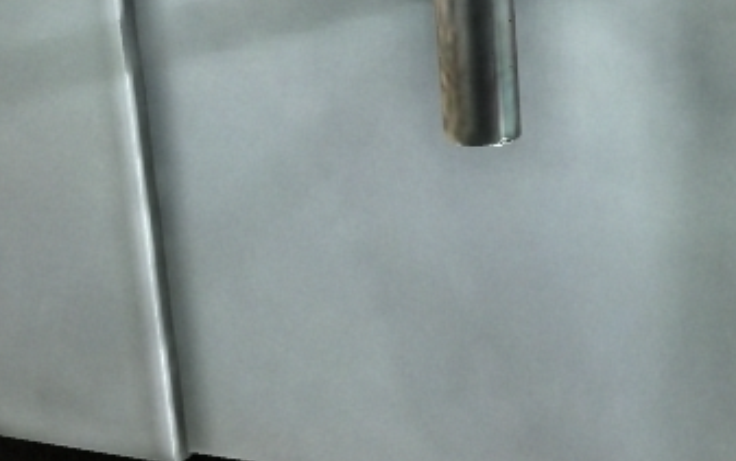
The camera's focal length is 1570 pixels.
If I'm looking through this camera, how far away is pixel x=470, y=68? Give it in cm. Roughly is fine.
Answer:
The distance from the camera to pixel x=470, y=68 is 23 centimetres.
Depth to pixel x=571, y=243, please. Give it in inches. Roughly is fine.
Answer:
From the lens, pixel x=571, y=243 is about 11 inches away.
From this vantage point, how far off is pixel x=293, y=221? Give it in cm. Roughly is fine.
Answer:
The distance between the lens and pixel x=293, y=221 is 30 centimetres.
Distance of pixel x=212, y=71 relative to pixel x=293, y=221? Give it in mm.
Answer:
Pixel x=293, y=221 and pixel x=212, y=71 sit about 32 millimetres from each other.
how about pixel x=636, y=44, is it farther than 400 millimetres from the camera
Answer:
no
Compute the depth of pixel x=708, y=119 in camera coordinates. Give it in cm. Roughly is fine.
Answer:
Seen from the camera, pixel x=708, y=119 lies at a depth of 26 centimetres.
